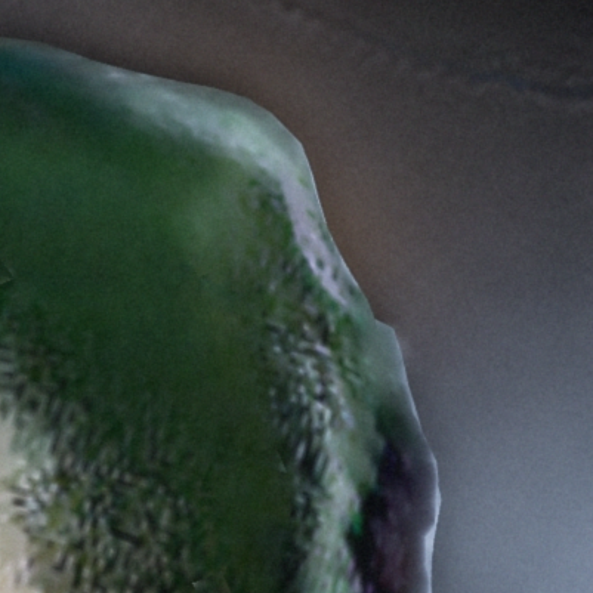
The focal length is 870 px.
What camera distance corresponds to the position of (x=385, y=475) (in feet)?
0.381

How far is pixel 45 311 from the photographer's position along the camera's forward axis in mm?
110

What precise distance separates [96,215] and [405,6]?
0.175ft

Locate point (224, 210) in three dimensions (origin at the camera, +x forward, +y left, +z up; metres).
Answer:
(0.114, 0.009, 0.011)

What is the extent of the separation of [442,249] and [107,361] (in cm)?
4.8

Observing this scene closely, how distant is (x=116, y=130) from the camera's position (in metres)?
0.112

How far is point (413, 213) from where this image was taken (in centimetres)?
12.3

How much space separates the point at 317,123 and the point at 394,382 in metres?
0.037

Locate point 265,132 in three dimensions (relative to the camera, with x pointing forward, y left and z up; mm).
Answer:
(116, 4, 22)

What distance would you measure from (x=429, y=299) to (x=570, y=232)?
24 mm

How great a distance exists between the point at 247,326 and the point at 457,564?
4.5cm

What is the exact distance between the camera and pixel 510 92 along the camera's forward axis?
12.6cm

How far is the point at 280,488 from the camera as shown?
113mm

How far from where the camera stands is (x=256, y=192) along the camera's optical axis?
0.115m

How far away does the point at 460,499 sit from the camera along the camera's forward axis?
12.2 cm

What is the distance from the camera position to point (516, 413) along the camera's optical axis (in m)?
0.124

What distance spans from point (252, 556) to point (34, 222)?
4.9 cm

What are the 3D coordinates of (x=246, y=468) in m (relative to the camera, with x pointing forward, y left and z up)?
(0.113, 0.006, -0.022)
